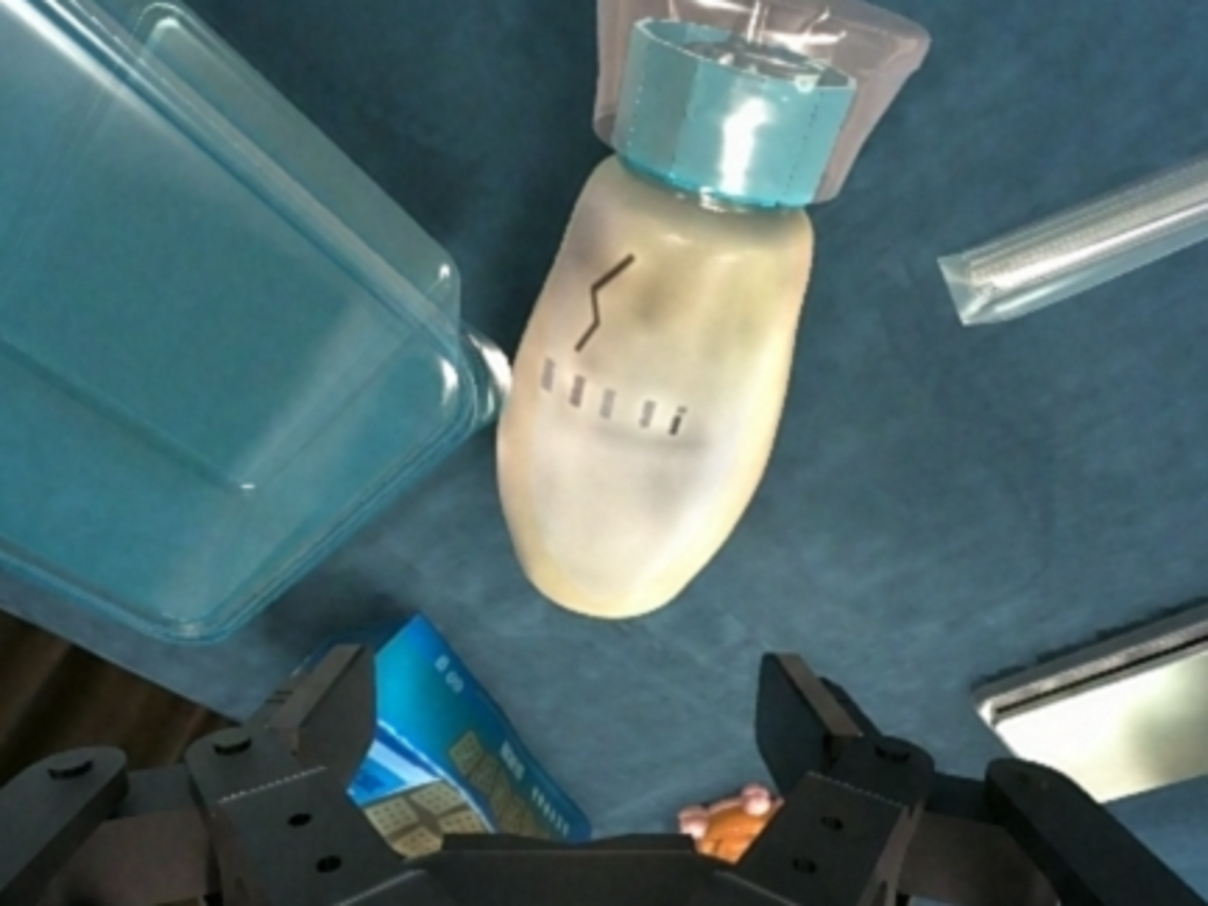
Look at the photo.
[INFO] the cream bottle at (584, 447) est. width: 66 mm
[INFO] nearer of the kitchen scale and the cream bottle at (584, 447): the cream bottle
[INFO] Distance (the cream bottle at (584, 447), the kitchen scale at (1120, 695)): 247 mm
